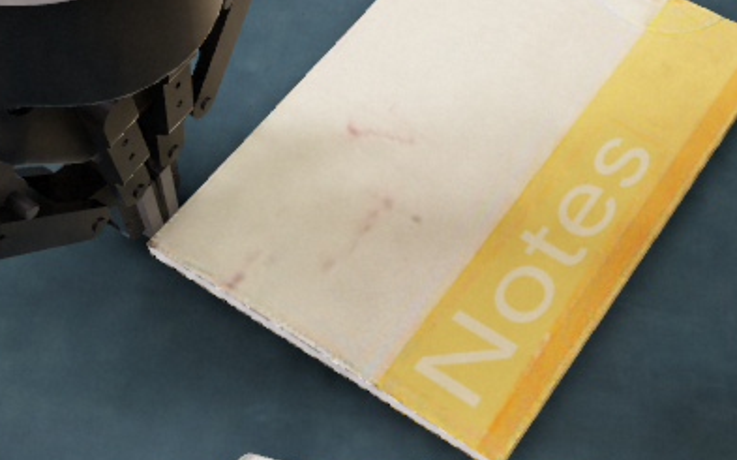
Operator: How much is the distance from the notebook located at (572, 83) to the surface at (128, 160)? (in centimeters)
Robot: Around 17.5 cm, point to point.
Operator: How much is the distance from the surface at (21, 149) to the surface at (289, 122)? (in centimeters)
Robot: Around 14.0 cm, point to point.
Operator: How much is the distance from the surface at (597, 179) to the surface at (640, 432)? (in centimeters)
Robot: Around 9.4 cm, point to point.
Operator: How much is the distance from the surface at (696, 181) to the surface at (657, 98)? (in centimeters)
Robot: Around 3.6 cm, point to point.
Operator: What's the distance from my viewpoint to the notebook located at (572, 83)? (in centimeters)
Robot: The camera is 39.8 cm from the notebook located at (572, 83).
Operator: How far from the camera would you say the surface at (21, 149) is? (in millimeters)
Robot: Roughly 271 mm from the viewpoint.
